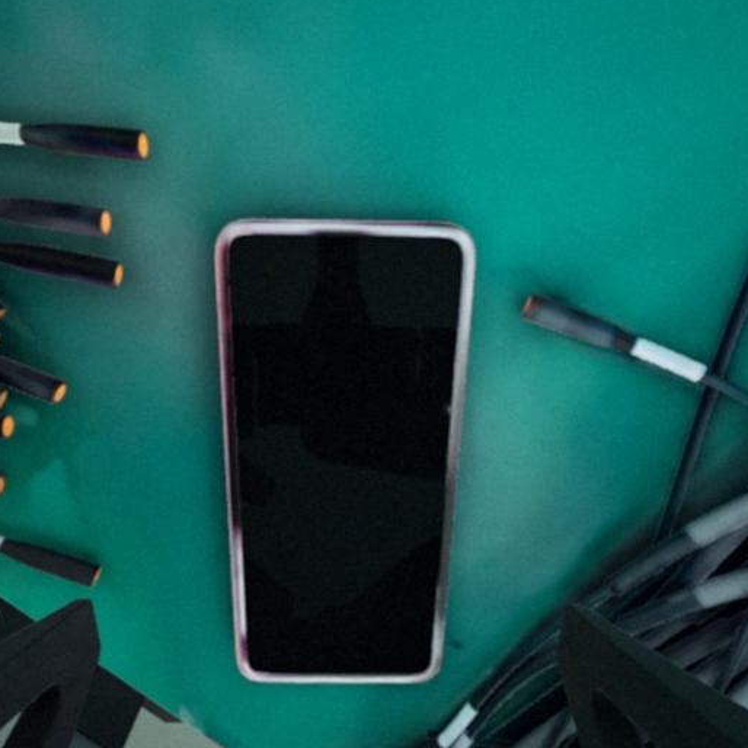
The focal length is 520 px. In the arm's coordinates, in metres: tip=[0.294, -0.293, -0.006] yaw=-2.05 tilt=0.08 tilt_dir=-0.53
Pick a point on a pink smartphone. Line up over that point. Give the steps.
Pink smartphone: pixel (373, 480)
Spot straight below the gripper: (333, 476)
Error right in the image ≈ 0.012 m
Error up in the image ≈ -0.002 m
Image right, in the arm's axes = (cos(yaw), sin(yaw)) = (cos(-2.05), sin(-2.05)) = (-0.461, -0.887)
Image up, in the arm's axes = (-sin(yaw), cos(yaw)) = (0.887, -0.461)
Move = error right * image right + error up * image up = 0.012 * (-0.461, -0.887) + (-0.002) * (0.887, -0.461) = (-0.007, -0.010) m
New position = tip + move = (0.294, -0.293) + (-0.007, -0.010) = (0.287, -0.303) m
Distance to move = sqrt((-0.007)^2 + (-0.010)^2) = 0.012 m
Lined up before moving (within 0.02 m)? 0.012 < 0.02, so yes
